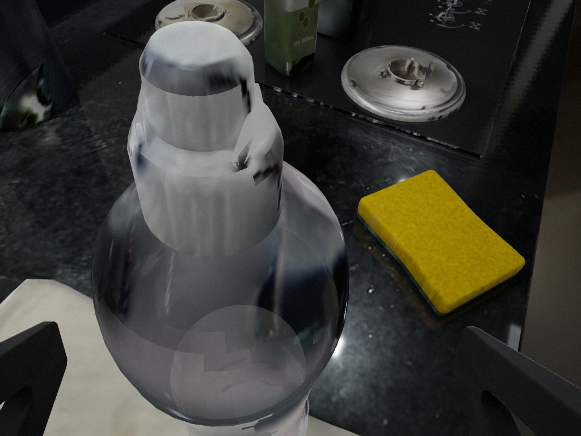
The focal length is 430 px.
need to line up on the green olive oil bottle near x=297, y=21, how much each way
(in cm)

1.9 cm to the right and 5.3 cm up

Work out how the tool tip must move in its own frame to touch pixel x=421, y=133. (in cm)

14.2 cm to the right, 4.5 cm down and 33.4 cm forward

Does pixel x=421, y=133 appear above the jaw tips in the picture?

yes

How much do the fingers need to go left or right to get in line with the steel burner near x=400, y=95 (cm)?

12.7 cm to the right

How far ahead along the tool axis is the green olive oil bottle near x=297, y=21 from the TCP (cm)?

38.7 cm

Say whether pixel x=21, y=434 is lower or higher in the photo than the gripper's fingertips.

lower

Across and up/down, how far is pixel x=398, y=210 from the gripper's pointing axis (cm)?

9.6 cm to the right and 7.5 cm down

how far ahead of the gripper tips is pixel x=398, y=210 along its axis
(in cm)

22.3 cm

